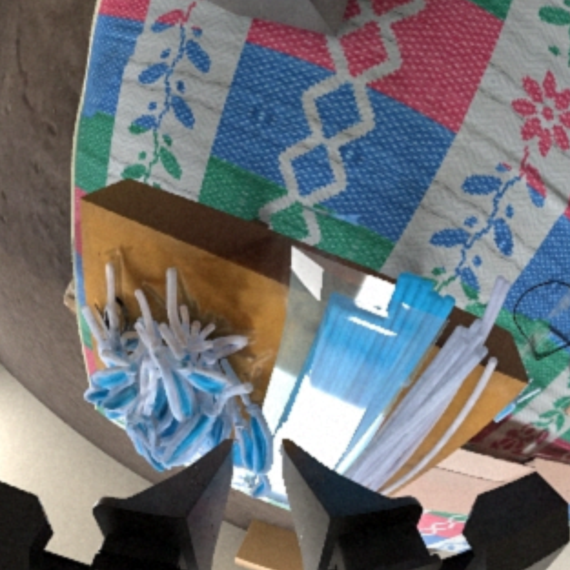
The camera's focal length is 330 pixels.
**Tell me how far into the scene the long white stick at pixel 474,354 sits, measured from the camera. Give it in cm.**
~18.4 centimeters.

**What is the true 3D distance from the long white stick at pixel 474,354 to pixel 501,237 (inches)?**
~11.8 inches.

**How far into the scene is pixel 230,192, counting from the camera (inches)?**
~18.4 inches.

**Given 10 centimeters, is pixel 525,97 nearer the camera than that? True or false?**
False.

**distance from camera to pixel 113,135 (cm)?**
~46.7 centimeters.

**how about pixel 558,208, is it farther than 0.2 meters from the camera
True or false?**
True.

